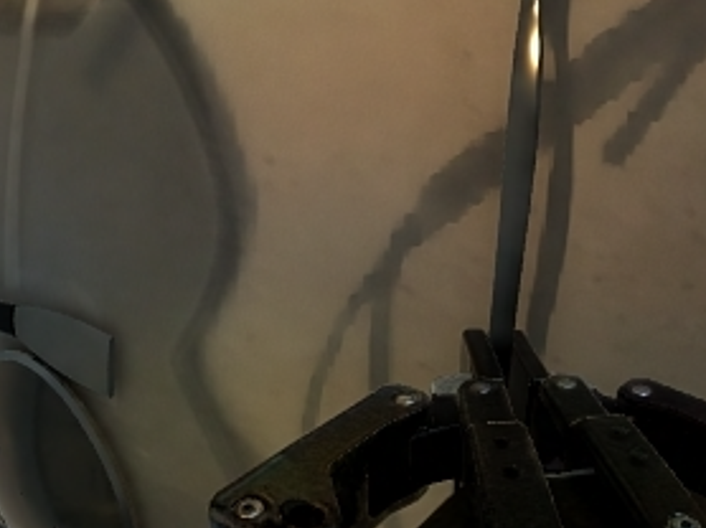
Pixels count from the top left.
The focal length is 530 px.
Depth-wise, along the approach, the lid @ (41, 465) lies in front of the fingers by 6.3 cm.
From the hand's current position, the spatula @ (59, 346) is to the left.
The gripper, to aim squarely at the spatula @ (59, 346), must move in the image down.
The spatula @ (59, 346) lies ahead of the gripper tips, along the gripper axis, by 8.5 cm.
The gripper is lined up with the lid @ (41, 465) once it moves 24.2 cm to the left and 11.0 cm down.
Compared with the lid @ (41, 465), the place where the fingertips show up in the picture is higher.
